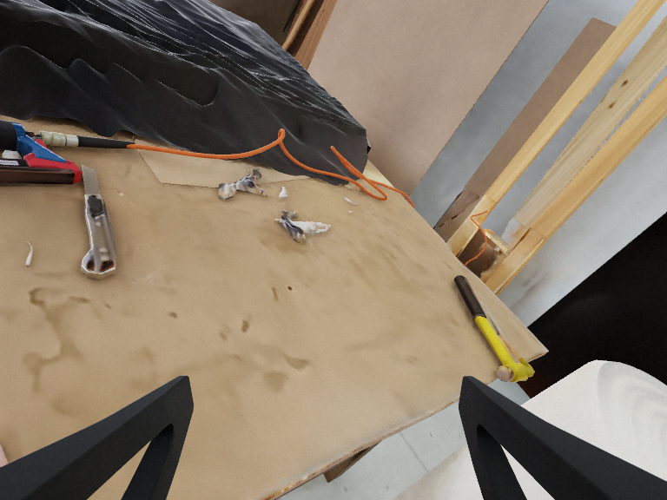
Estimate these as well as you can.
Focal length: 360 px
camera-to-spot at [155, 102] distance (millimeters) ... 697
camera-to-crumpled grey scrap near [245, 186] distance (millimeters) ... 678
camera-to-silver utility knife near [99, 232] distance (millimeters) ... 438
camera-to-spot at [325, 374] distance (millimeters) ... 453
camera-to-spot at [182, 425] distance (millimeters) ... 113
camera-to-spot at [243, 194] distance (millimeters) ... 676
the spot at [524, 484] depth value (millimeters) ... 348
